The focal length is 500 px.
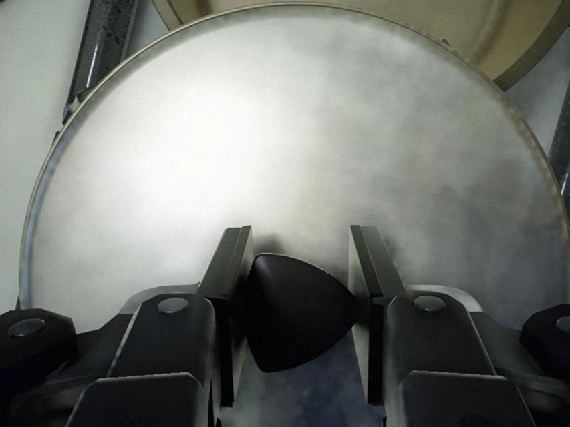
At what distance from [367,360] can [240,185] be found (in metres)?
0.065

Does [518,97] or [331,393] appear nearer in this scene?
[331,393]

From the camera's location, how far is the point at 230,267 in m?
0.093

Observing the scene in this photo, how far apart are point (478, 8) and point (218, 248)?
185 millimetres

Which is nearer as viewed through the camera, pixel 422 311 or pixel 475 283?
pixel 422 311

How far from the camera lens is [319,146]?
0.441ft

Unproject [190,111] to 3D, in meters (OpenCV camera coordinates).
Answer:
(-0.026, -0.028, 0.136)

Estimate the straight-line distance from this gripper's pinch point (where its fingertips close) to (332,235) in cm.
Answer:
1.8

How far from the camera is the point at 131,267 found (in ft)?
0.451

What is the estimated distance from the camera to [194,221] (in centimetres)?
13.6

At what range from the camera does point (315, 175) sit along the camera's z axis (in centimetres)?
13.4

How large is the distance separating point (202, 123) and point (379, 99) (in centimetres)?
4.8

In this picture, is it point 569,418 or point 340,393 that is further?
point 340,393

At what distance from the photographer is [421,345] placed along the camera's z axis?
2.45 inches

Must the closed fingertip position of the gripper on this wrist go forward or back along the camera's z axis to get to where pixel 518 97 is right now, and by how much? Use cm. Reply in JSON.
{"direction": "forward", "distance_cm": 15.1}

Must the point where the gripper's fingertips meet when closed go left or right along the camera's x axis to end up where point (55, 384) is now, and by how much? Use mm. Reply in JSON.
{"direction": "left", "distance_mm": 34}

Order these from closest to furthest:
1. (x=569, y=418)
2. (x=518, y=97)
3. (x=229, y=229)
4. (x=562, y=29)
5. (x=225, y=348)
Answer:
(x=569, y=418) < (x=225, y=348) < (x=229, y=229) < (x=562, y=29) < (x=518, y=97)

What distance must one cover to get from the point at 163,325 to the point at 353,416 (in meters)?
0.087

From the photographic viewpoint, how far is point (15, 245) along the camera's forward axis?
0.868 feet

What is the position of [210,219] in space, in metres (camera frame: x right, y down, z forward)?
(-0.020, 0.002, 0.135)

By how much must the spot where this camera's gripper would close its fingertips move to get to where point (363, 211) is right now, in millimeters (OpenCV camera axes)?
(17, -13, 15)

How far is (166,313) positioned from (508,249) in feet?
0.334

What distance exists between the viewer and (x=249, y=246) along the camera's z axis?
0.366 feet

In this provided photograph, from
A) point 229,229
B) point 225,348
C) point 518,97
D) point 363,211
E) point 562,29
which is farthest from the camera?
point 518,97

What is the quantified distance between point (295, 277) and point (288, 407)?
0.176 feet

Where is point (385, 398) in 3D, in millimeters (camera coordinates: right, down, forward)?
(17, 30, 81)

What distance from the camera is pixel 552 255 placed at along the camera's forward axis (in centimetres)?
13.7
